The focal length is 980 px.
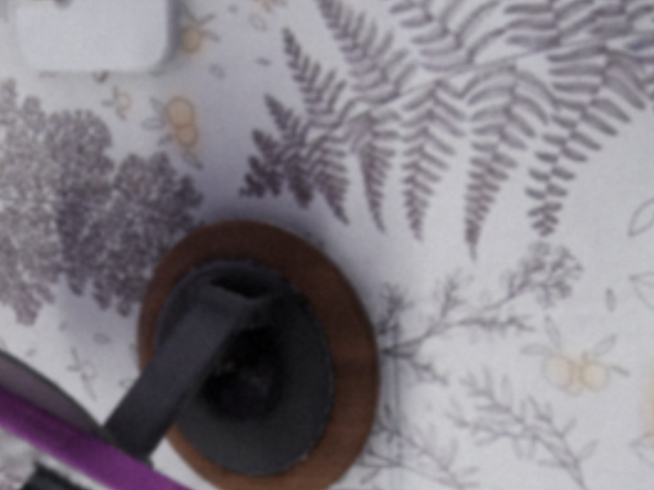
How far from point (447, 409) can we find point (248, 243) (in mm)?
81

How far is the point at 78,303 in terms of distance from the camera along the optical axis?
1.201ft

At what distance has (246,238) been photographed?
1.025 feet

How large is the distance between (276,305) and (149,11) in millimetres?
103

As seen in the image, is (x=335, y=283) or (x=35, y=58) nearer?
(x=335, y=283)

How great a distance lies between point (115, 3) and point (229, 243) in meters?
0.09

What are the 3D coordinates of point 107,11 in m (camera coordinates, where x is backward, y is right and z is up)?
(-0.330, -0.071, 0.076)

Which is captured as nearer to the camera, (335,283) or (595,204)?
(595,204)

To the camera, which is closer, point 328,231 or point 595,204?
point 595,204

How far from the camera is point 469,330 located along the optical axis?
28.3cm

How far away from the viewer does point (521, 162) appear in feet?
0.88

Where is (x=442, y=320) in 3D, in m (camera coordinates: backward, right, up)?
(-0.288, 0.034, -0.022)

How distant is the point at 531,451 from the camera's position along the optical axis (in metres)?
0.28

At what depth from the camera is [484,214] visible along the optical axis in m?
0.28

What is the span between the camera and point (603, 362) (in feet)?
0.86

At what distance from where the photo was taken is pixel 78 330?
368mm

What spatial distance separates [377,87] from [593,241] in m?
0.08

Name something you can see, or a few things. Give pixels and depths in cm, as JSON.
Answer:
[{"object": "phone stand", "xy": [239, 300], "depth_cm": 29.5}]
